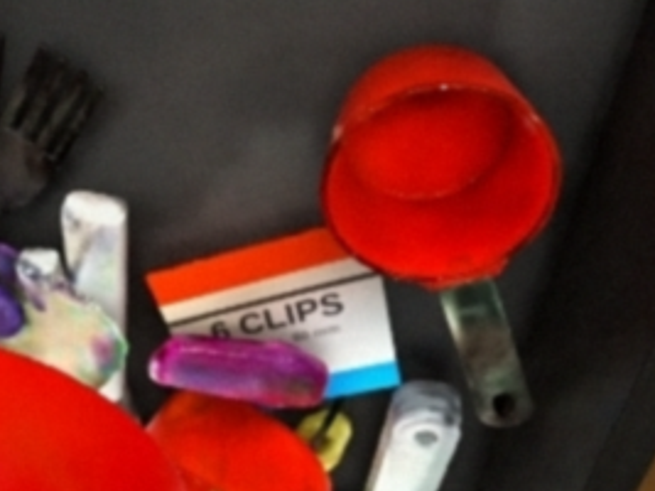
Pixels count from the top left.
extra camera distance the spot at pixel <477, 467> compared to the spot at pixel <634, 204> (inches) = 4.2
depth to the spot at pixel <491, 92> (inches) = 7.5
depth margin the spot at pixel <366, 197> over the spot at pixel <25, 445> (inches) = 5.9
